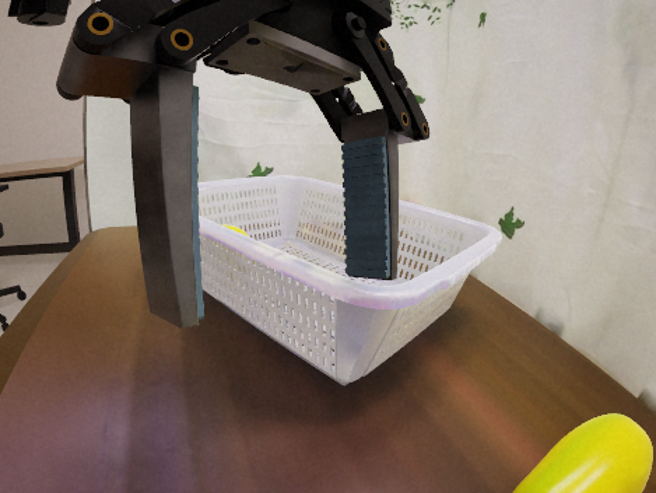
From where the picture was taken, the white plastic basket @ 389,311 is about 211 mm away.
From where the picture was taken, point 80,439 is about 160 mm away.
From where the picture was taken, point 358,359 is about 228 mm away.
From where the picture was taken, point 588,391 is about 255 mm away.
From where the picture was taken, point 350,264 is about 156 mm away.
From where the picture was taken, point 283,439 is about 200 mm away.
